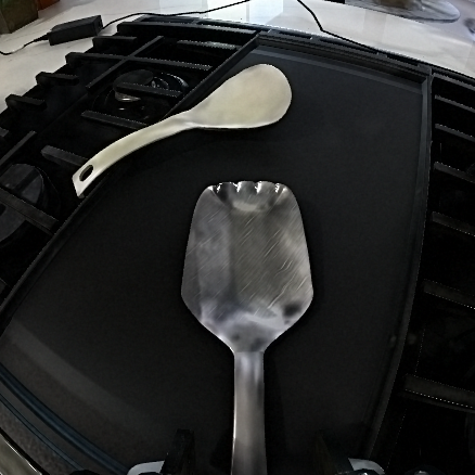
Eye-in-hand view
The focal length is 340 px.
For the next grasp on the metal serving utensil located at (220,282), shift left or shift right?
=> left
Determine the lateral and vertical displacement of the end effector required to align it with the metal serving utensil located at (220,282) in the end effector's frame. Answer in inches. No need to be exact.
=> left by 1 in, up by 3 in
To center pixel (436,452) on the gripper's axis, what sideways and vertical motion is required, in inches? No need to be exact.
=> right by 5 in, down by 2 in
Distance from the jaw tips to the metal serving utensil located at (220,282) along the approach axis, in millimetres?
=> 54 mm
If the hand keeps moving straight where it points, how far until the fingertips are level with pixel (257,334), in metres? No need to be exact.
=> 0.04 m
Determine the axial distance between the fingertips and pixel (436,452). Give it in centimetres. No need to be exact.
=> 4 cm
